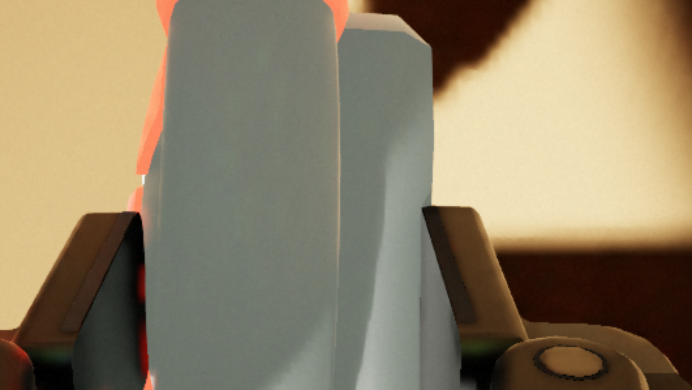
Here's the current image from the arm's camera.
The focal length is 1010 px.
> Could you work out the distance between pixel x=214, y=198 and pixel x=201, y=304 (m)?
0.010 m
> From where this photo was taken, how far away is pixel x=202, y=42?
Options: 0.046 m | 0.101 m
0.101 m
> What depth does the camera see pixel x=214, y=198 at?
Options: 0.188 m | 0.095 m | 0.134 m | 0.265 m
0.095 m
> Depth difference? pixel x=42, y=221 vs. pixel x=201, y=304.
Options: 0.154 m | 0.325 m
0.154 m
